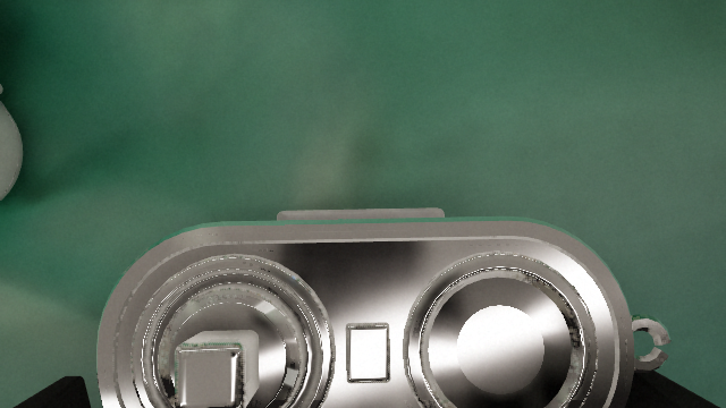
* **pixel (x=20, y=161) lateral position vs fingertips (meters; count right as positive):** -0.083
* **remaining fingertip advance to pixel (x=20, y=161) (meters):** 0.068
